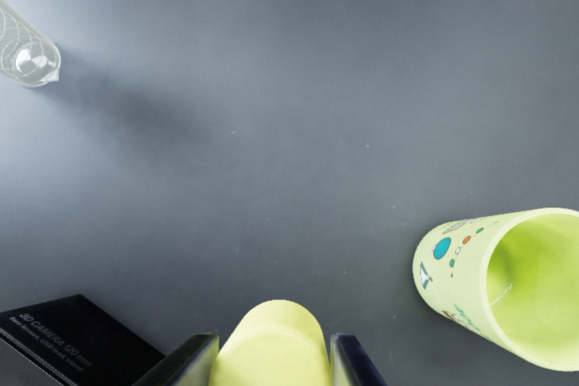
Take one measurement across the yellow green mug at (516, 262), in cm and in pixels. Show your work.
True size ≈ 7.4 cm
Edges: (516, 212), (516, 355)
Apparent size = 355 - 212 = 143 px
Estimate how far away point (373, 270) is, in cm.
24.7
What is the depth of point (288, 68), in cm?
26.5
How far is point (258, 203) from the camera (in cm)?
25.3
